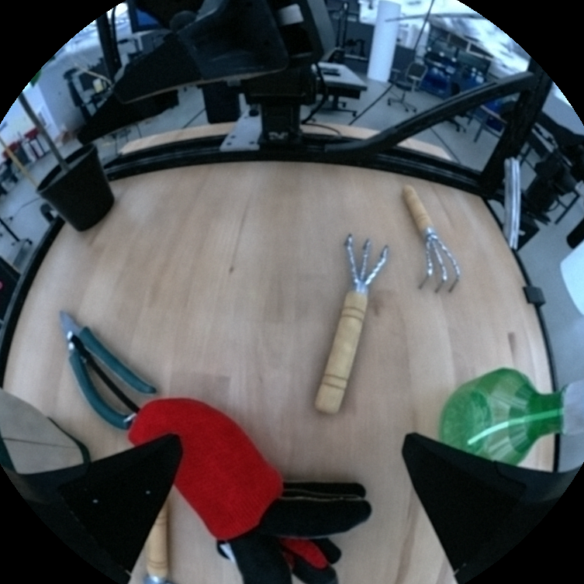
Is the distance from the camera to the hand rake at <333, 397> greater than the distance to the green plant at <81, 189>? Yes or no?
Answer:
no
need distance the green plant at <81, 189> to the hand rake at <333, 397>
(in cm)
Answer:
Somewhere around 35.8 centimetres.
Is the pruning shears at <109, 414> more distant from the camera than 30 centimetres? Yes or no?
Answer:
no
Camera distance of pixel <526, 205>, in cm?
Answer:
Depth: 28.1 centimetres.
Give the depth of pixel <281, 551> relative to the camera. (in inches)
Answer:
Maybe 2.5 inches.
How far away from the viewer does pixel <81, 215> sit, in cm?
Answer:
21.3 centimetres from the camera.
